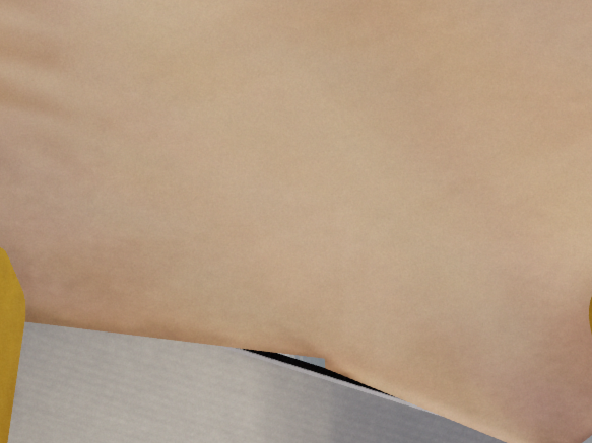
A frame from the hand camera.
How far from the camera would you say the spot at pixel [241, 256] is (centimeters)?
Roughly 13.9 centimeters from the viewpoint.

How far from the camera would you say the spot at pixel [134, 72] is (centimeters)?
Roughly 11.7 centimeters from the viewpoint.

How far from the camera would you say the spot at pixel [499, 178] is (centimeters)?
Roughly 12.8 centimeters from the viewpoint.

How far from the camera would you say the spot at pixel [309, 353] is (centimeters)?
Roughly 15.4 centimeters from the viewpoint.

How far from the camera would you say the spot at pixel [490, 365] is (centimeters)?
Roughly 15.5 centimeters from the viewpoint.

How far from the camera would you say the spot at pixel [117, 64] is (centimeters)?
Roughly 11.7 centimeters from the viewpoint.

